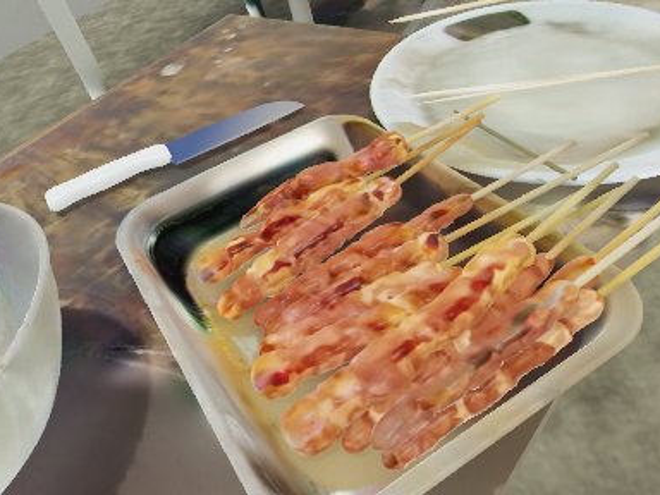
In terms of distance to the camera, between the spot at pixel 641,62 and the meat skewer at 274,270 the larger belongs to the spot at pixel 641,62.
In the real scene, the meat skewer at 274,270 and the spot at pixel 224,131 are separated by 9.1 in, point to point.
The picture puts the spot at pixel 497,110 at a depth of 18.9 in.
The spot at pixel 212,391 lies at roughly 11.2 in from the camera.
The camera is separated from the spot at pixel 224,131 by 21.4 in.
